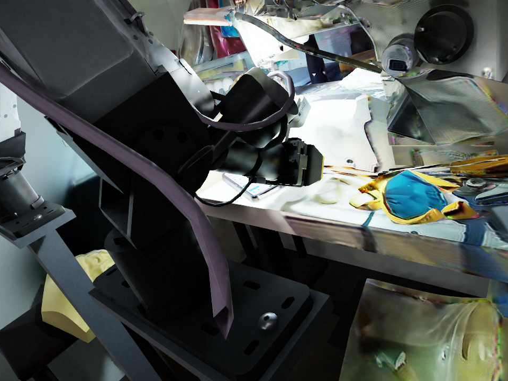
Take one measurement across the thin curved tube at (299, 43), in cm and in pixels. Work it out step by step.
Actual span ≈ 17.5 cm
Opposite edges: (234, 16), (357, 67)
Span in the image = sqrt((357 - 234)^2 + (67 - 16)^2) = 133 px
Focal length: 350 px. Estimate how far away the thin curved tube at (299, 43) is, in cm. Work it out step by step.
Depth = focal length * actual span / span in the image = 350 * 17.5 / 133 = 46.1 cm
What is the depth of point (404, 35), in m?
0.41
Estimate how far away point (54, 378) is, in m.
0.81
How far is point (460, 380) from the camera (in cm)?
36.7
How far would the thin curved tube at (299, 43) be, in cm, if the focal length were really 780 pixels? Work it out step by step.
Depth = focal length * actual span / span in the image = 780 * 17.5 / 133 = 102.6 cm
